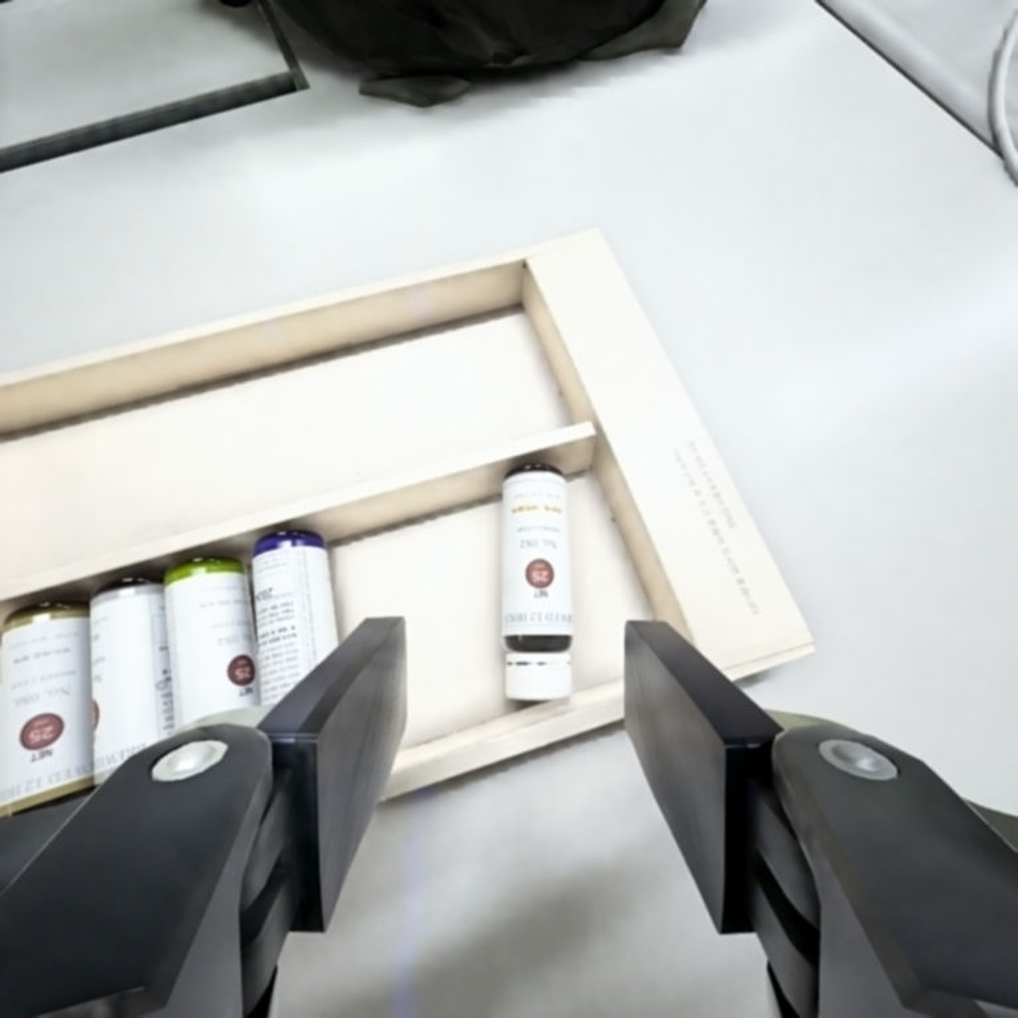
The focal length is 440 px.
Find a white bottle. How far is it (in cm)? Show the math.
Pixel: (528, 566)
Edges: (537, 464), (537, 653)
Span in the image = 653 - 464 = 189 px
Real span ≈ 6.3 cm
Depth = focal length * real span / span in the image = 440 * 6.3 / 189 = 14.7 cm
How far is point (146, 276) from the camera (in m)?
0.217
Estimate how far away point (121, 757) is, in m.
0.125
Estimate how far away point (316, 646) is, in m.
0.139
